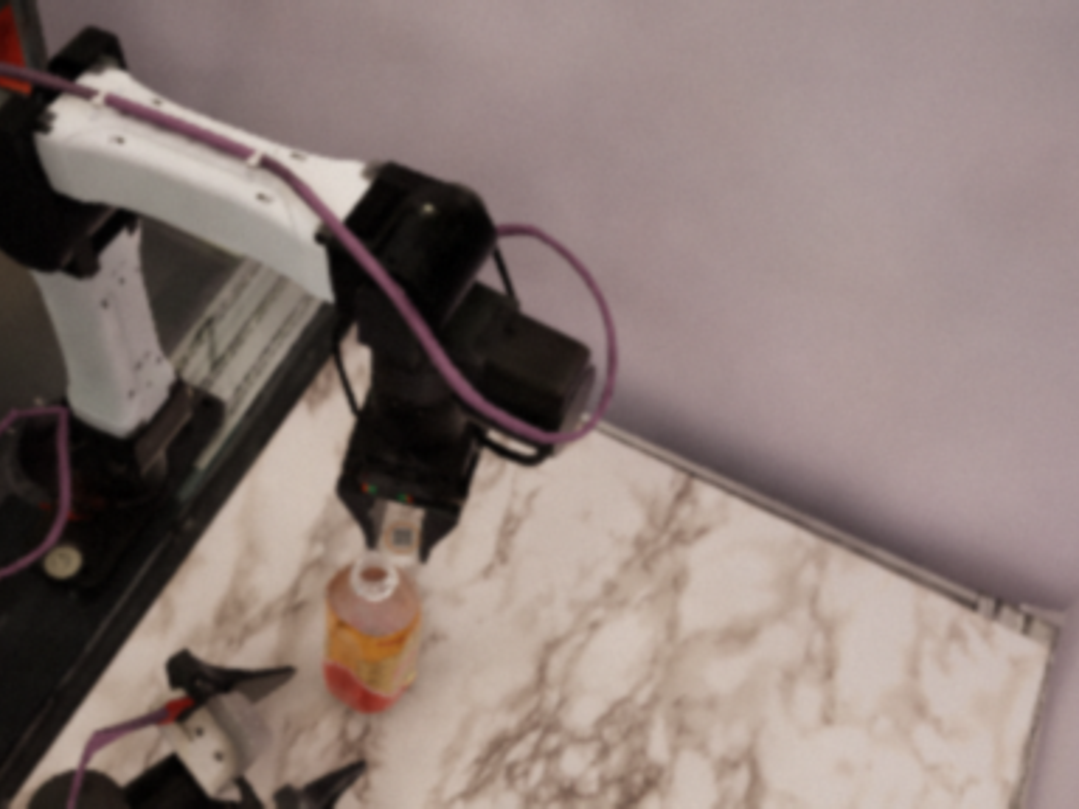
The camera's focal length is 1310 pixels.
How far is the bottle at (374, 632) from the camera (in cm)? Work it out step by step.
True size ≈ 7.0 cm
Edge pixels: (323, 628), (420, 636)
Size in the image = √((420 − 323)² + (636 − 628)²) = 97 px
Distance from the camera = focal length × true size ÷ size in the image = 1310 × 7.0 ÷ 97 = 94.5 cm
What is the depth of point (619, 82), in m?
0.945
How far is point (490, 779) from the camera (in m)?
1.024
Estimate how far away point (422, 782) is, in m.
1.014
